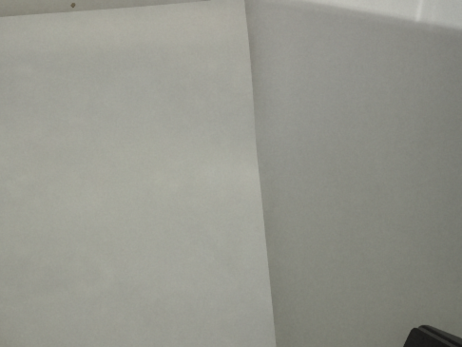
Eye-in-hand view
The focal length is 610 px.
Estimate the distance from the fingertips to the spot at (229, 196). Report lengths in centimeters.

6.8 cm, roughly.

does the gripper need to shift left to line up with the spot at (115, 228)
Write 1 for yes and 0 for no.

1

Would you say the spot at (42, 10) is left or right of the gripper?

The spot at (42, 10)? left.

